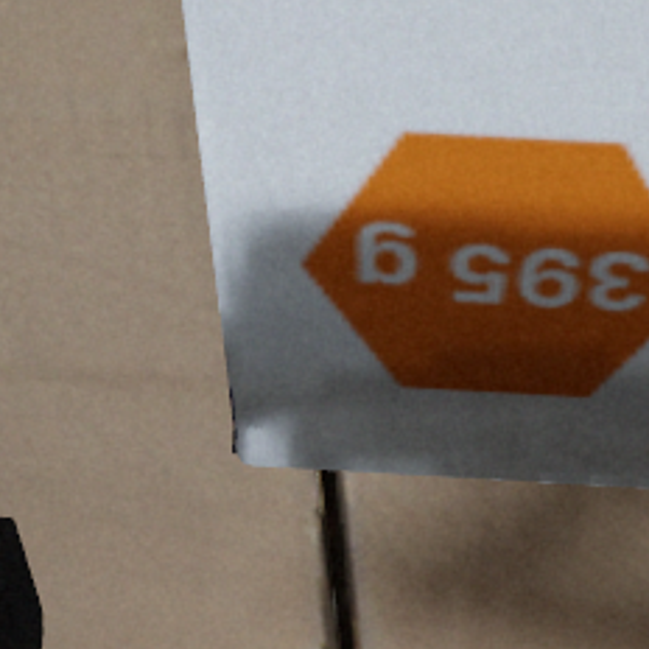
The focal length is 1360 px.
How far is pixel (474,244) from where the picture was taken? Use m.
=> about 0.105 meters
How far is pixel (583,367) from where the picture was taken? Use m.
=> about 0.114 meters
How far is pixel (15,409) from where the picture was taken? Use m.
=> about 0.187 meters
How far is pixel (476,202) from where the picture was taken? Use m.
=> about 0.102 meters
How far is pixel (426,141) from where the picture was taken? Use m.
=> about 0.098 meters
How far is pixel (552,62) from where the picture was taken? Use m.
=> about 0.092 meters
